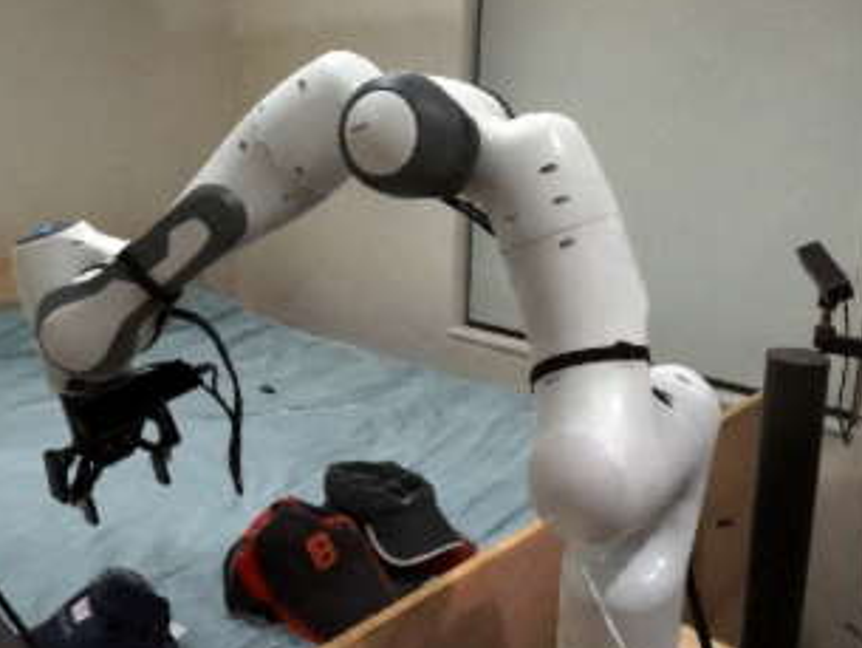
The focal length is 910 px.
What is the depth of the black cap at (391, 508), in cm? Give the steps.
Actual span ≈ 11.9 cm
Edges: (369, 537), (419, 475)
Apparent span = √((419 − 369)² + (537 − 475)²) = 80 px
Distance from the camera = focal length × actual span ÷ apparent span = 910 × 11.9 ÷ 80 = 135.4 cm
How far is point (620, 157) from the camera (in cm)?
251.8
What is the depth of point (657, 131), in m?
2.442
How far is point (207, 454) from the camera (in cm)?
173.9
